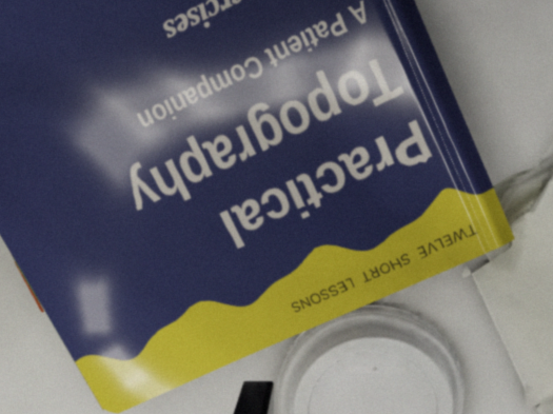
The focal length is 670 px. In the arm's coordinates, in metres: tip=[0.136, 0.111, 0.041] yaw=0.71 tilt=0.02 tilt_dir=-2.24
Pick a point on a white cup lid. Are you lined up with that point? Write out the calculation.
White cup lid: pixel (395, 369)
Going straight down, the gripper lands at: (406, 282)
Offset right in the image ≈ 0.000 m
Offset up in the image ≈ -0.049 m
Image right, in the arm's axes = (cos(yaw), sin(yaw)) = (cos(0.71), sin(0.71)) = (0.758, 0.652)
Image up, in the arm's axes = (-sin(yaw), cos(yaw)) = (-0.652, 0.758)
Move = offset right * image right + offset up * image up = 0.000 * (0.758, 0.652) + (-0.049) * (-0.652, 0.758) = (0.032, -0.037) m
Goal = tip + move = (0.136, 0.111) + (0.032, -0.037) = (0.168, 0.074) m
Length of the move = sqrt(0.032^2 + (-0.037)^2) = 0.049 m
Lined up (within 0.02 m)? 0.049 >= 0.02, so no
